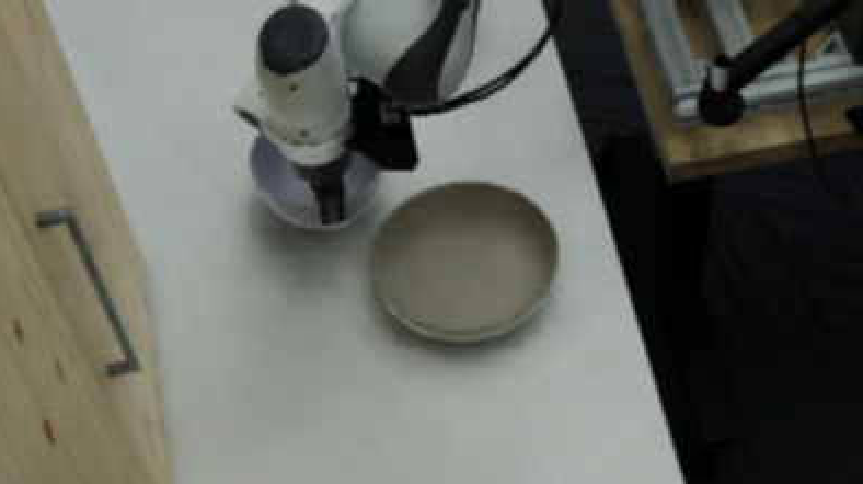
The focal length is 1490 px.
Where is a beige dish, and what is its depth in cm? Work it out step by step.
Position in the image: (487, 242)
Opposite edges: (370, 261), (557, 261)
Span in the image = 557 - 370 = 187 px
Physical span ≈ 21.7 cm
Distance from the camera = focal length × physical span / span in the image = 1490 × 21.7 / 187 = 172.9 cm
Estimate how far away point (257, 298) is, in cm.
178.8
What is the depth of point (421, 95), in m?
1.46
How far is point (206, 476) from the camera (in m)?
1.67
